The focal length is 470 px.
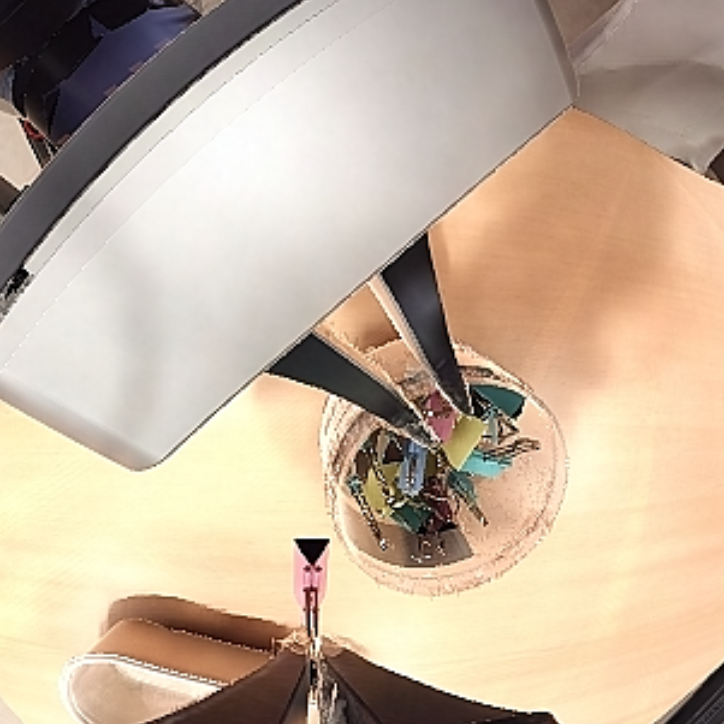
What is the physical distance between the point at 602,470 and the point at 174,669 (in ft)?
0.918

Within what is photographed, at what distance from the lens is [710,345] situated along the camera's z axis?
0.825ft

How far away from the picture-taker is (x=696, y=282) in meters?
0.239

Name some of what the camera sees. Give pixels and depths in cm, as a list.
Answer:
- pink binder clip (306, 549): 13.8 cm

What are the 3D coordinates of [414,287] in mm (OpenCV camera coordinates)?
(14, -20, 121)

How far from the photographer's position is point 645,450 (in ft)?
0.860

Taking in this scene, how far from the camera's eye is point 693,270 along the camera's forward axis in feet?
0.776

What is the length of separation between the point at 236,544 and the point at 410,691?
19.0cm

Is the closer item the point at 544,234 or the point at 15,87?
the point at 15,87

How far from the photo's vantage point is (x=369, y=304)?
0.705ft

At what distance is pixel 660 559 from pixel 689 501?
0.169ft

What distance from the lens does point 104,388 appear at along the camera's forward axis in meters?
0.035

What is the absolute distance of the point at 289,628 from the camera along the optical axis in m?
0.258

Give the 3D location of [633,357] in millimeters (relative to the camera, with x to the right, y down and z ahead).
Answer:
(160, -7, 243)

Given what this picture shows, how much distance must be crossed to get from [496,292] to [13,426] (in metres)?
0.265

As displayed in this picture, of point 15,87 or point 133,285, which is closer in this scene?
point 133,285

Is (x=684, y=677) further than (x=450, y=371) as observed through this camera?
Yes

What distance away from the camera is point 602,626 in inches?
11.98
